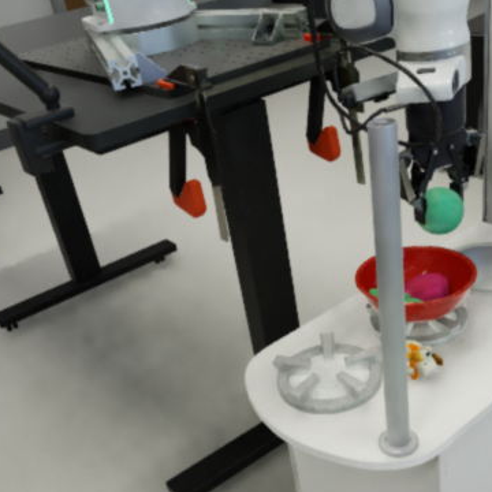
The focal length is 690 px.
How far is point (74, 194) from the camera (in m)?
1.98
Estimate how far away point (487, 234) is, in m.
1.15
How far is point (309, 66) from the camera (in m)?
1.01
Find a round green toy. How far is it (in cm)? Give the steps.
Location: (442, 204)
Edge pixels: (438, 234), (448, 187)
Apparent size = √((448 − 438)² + (234 − 187)²) = 48 px
Physical size ≈ 6.4 cm
Distance = focal length × physical size / apparent size = 690 × 6.4 / 48 = 92.0 cm
